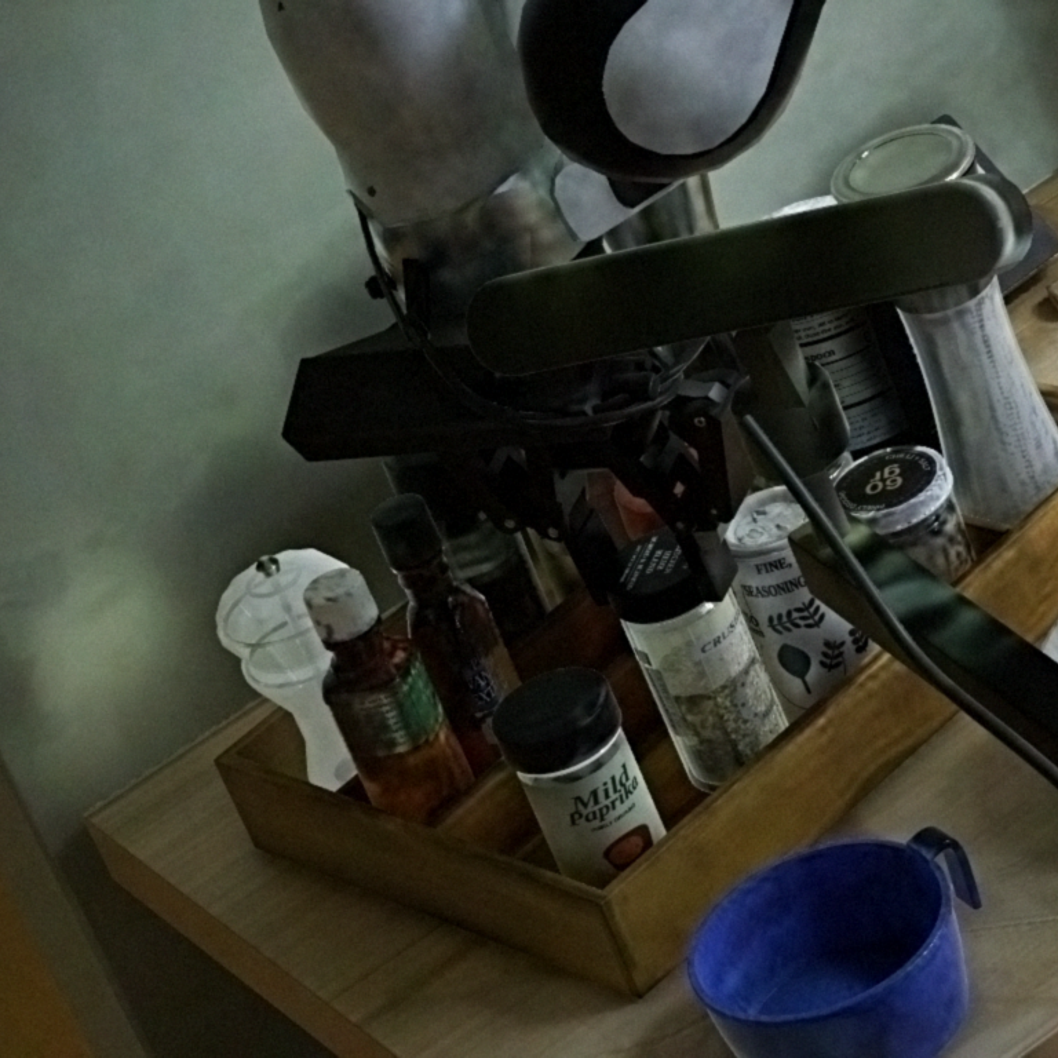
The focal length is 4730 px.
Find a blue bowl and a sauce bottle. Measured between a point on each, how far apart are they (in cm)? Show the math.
Blue bowl: at (816, 931), depth ≈ 190.5 cm
Sauce bottle: at (407, 704), depth ≈ 199.9 cm
Gap across the image ≈ 18.9 cm
Depth gap = 199.9 − 190.5 = 9.4 cm
Straight-line distance = √(gap across the image² + depth gap²) = √(18.9² + 9.4²) = 21.1 cm
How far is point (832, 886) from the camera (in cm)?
189.8
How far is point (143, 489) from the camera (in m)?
2.18
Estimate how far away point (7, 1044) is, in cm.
377.6
